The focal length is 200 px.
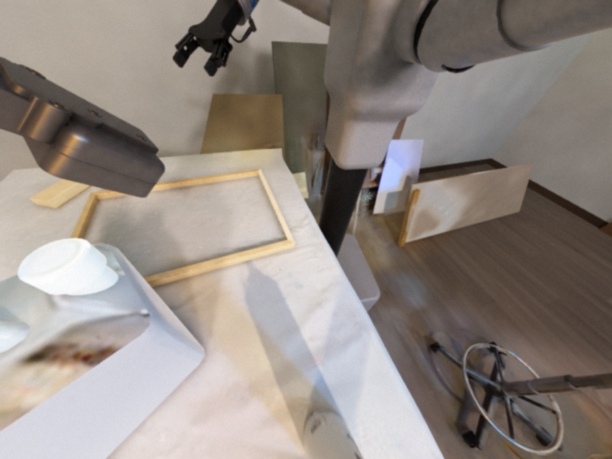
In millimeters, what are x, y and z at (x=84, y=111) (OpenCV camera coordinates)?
(-99, -53, 88)

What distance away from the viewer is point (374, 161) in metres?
0.569

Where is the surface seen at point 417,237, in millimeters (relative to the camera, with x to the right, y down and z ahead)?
(962, 72, 1694)

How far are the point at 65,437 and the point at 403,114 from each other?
0.664 metres

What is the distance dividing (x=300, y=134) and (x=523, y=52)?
48.85 inches

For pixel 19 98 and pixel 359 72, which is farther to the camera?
pixel 359 72

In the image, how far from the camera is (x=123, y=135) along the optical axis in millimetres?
100

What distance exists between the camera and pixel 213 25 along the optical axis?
363mm

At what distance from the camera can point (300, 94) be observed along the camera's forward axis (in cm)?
117.6

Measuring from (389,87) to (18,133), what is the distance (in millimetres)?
492

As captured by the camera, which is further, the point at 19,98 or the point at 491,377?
the point at 491,377

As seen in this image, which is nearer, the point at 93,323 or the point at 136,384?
the point at 93,323

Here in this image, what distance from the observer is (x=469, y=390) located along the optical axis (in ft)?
2.942

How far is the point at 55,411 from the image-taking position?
128 millimetres

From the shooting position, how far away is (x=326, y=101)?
127.8 centimetres

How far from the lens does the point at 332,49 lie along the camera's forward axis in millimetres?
469

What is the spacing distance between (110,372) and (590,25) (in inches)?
16.15
